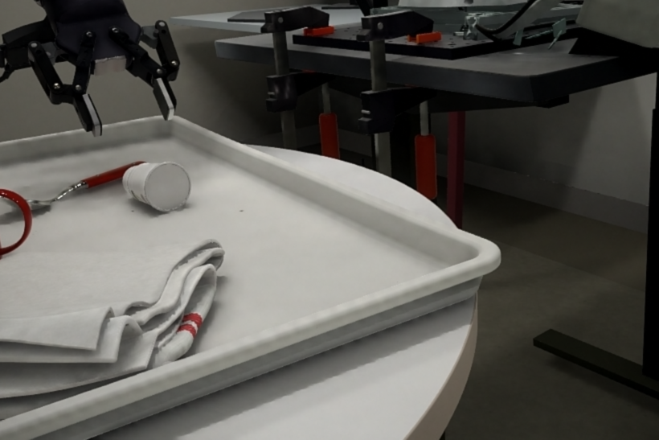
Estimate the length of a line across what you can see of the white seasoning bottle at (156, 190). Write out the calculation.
Actual span ~ 4.2 cm
Opposite edges: (156, 163), (156, 209)
Apparent span = 209 - 163 = 46 px
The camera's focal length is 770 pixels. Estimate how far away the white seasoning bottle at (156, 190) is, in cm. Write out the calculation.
Distance = focal length * actual span / apparent span = 770 * 4.2 / 46 = 70.3 cm
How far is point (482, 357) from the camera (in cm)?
187.4
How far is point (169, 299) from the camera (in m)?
0.465
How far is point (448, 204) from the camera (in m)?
2.177
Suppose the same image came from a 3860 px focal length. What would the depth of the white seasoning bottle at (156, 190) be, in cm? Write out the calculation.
Distance = focal length * actual span / apparent span = 3860 * 4.2 / 46 = 352.4 cm
